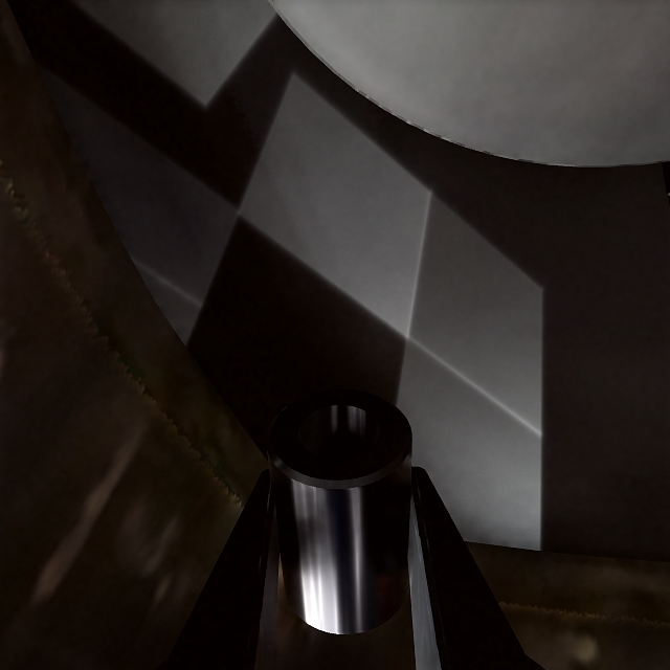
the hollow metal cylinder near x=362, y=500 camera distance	2.9 inches
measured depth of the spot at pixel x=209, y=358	6.7 inches
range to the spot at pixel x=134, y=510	6.0 inches
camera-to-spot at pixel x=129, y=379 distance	5.9 inches
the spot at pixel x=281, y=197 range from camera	5.0 inches
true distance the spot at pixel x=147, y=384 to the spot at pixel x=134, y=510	1.0 inches
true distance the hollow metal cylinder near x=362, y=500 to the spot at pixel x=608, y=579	6.3 inches
